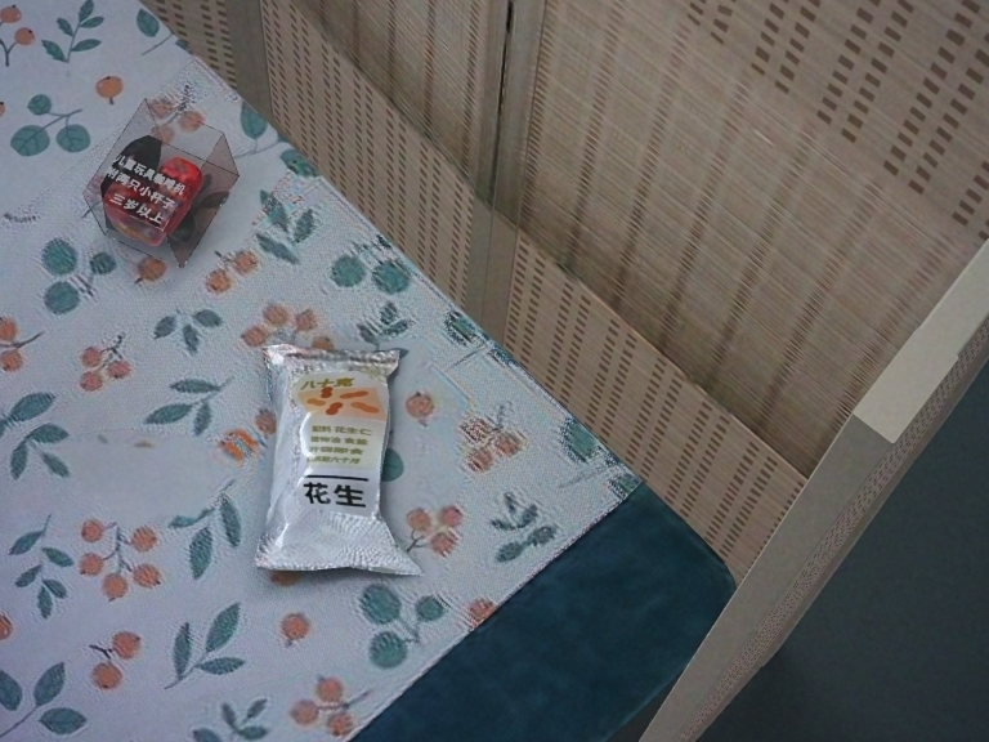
Would you say the clear box is wider than 0.2 ft? (Y/N) -> Y
please estimate depth for the clear box
Roughly is fine. -> ~5 ft
